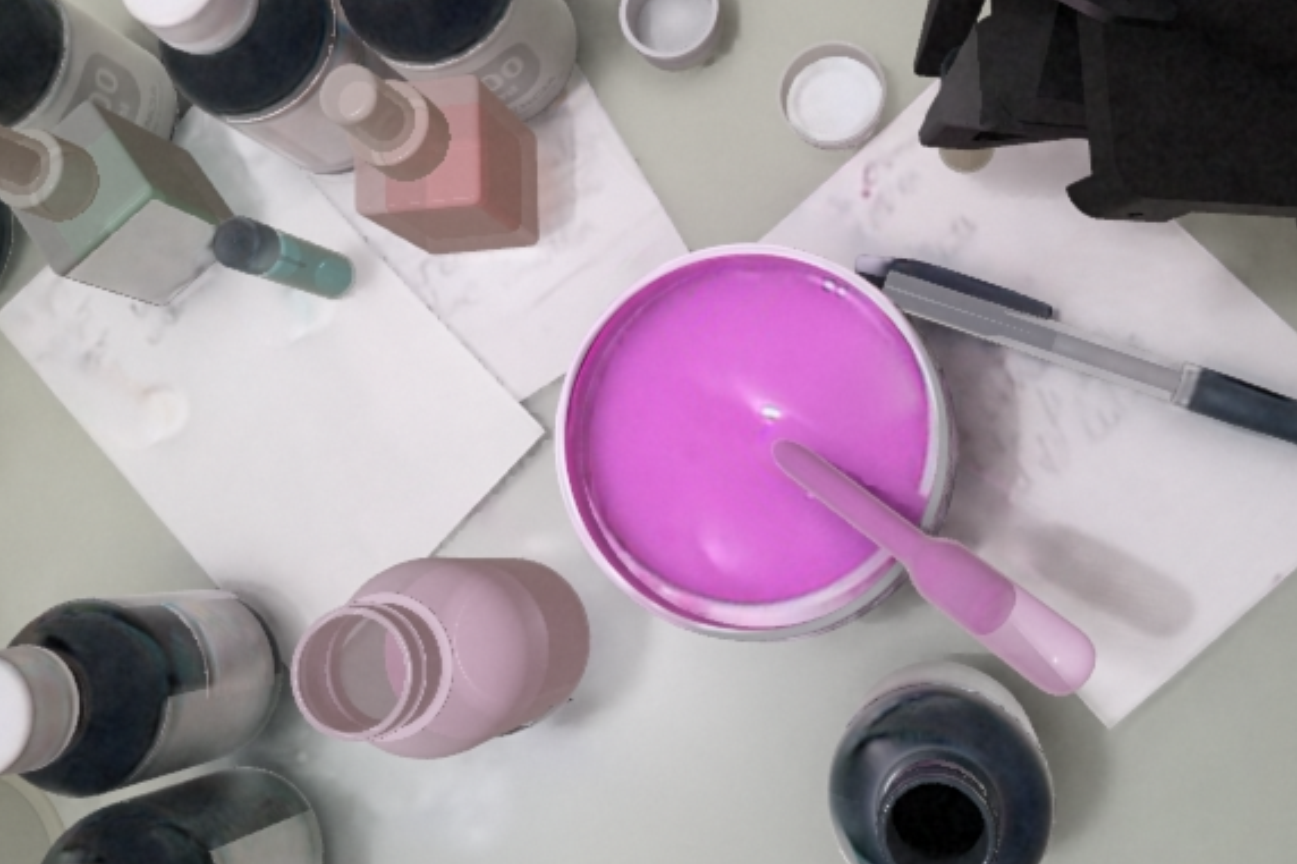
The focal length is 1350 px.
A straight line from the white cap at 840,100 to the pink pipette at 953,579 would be 16.0 centimeters long.
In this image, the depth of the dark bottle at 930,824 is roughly 35.1 centimeters.
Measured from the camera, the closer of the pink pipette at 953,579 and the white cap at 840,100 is the pink pipette.
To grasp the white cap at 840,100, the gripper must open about 3.2 centimeters.
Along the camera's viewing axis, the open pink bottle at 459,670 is 29.6 centimeters out.
